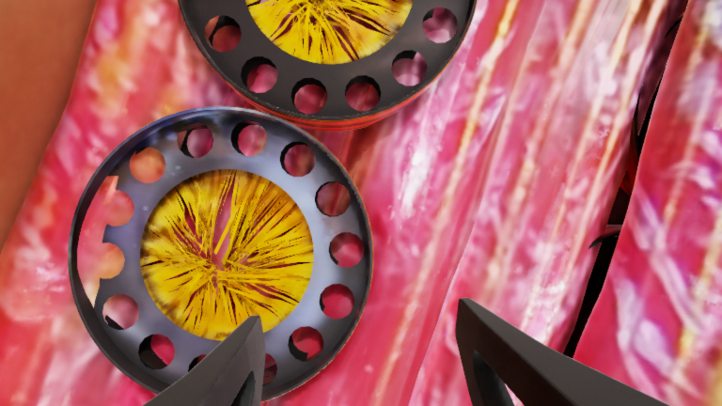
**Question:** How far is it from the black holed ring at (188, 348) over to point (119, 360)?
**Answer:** Approx. 3.6 cm.

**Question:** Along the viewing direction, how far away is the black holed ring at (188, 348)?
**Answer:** Approx. 22.4 cm.

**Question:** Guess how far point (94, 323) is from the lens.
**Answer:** Approx. 21.7 cm.

